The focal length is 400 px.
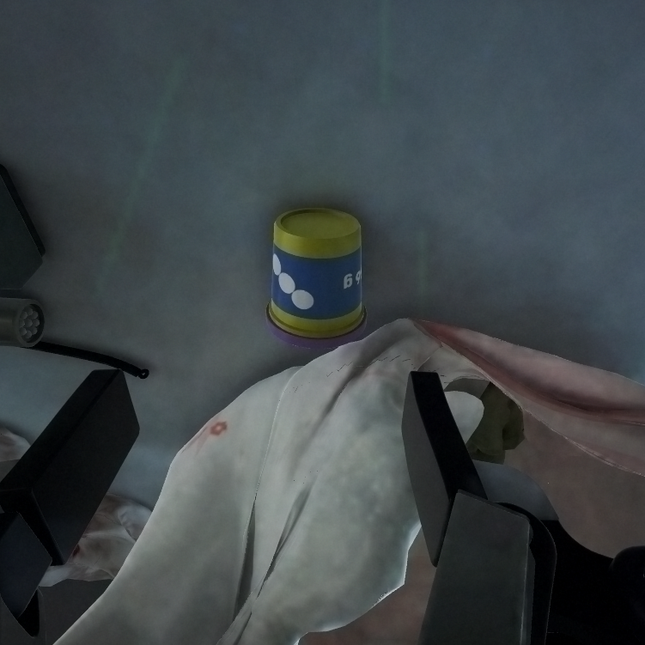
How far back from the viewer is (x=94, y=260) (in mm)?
212

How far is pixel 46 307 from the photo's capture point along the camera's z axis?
0.236 meters

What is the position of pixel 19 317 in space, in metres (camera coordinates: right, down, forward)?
(-0.162, -0.003, 0.216)

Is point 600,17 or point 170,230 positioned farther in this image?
point 170,230

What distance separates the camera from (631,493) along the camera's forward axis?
31.9cm

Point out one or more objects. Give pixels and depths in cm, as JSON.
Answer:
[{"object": "blue yellow container", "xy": [329, 242], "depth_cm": 16.2}]

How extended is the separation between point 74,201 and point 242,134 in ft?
0.289

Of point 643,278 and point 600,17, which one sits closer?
point 600,17

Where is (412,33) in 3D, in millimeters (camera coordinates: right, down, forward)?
(32, -103, 143)

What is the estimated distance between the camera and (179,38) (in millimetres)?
143

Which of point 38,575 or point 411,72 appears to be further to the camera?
point 411,72

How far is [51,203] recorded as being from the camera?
0.189 m

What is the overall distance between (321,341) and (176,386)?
15.7 centimetres

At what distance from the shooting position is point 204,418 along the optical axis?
1.064 ft

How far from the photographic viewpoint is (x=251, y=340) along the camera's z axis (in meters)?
0.258

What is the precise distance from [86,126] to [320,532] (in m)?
0.181

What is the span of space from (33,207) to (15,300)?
0.199 feet

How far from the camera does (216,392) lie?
29.8 centimetres
